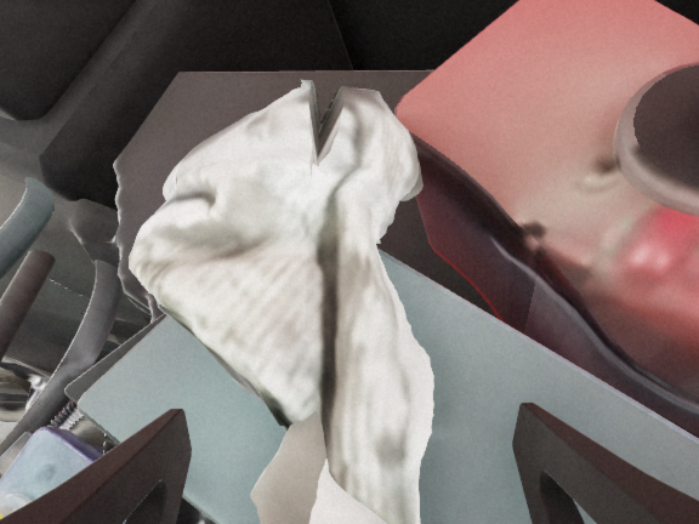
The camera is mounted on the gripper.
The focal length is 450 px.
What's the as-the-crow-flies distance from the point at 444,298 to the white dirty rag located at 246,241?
72 millimeters
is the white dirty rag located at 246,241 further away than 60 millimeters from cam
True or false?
True
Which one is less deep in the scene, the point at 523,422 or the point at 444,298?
The point at 523,422
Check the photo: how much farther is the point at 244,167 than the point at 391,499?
24 millimeters
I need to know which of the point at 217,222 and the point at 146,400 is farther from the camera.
The point at 146,400
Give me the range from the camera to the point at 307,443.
109 millimeters
